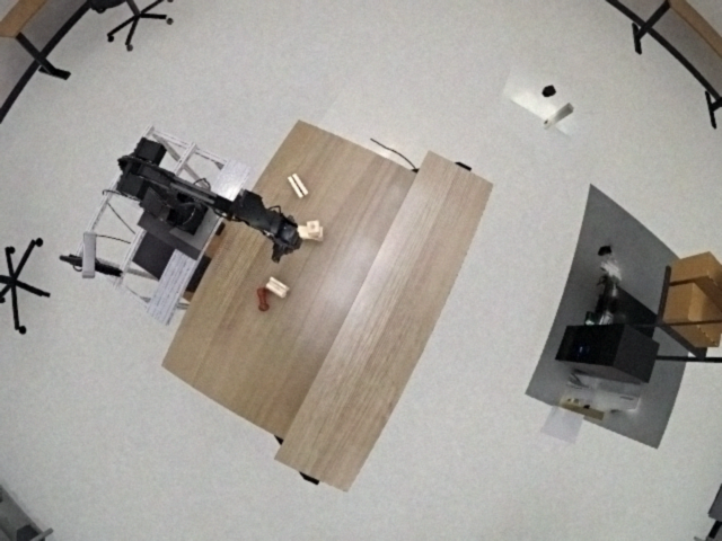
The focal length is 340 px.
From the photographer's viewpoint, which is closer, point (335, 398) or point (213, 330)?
point (335, 398)

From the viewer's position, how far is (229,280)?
0.832 metres

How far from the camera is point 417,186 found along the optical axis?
2.477ft

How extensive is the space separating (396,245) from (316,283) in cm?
23.6

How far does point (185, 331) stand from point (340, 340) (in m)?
0.437

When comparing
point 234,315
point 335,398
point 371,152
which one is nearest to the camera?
point 335,398

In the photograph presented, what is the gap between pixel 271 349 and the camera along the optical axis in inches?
31.90

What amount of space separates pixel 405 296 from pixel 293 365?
332 mm

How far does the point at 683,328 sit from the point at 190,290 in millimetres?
2139

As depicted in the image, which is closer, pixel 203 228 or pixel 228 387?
pixel 228 387

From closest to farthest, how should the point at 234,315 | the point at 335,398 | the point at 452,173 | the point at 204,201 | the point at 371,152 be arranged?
the point at 204,201, the point at 335,398, the point at 452,173, the point at 234,315, the point at 371,152

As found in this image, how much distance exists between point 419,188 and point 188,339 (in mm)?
697

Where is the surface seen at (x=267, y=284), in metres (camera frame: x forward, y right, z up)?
(0.801, -0.227, -0.034)

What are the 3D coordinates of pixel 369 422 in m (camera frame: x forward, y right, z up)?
(0.668, 0.018, -0.322)

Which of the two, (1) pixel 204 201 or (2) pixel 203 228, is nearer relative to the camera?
(1) pixel 204 201

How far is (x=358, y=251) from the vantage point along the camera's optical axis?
0.860 metres

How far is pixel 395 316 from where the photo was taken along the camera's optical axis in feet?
2.317

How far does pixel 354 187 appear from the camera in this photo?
887 mm

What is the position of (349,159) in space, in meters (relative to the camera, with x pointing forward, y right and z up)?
(0.900, -0.033, 0.307)

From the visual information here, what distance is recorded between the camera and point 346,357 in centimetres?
68.8

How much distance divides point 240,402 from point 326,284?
0.381 m

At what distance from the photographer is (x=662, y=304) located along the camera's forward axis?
3.603ft

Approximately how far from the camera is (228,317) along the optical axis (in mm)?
817
